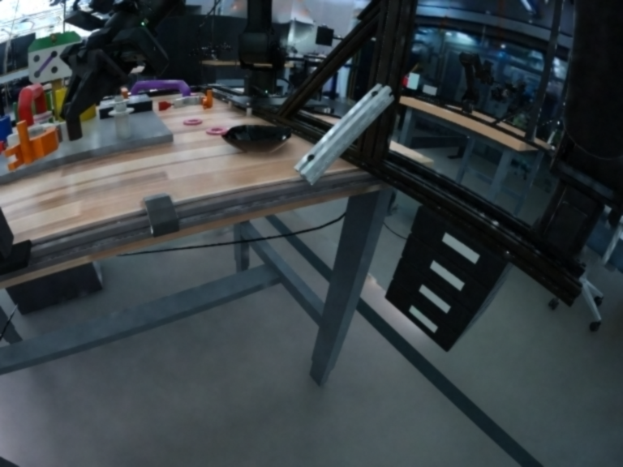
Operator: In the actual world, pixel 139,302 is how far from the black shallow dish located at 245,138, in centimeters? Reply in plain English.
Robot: Estimated: 103.6 cm.
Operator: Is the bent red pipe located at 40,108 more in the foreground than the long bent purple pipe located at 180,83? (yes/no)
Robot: yes
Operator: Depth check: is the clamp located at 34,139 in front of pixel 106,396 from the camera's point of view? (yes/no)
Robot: yes
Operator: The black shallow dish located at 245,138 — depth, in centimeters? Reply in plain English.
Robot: It's 41.2 cm away.
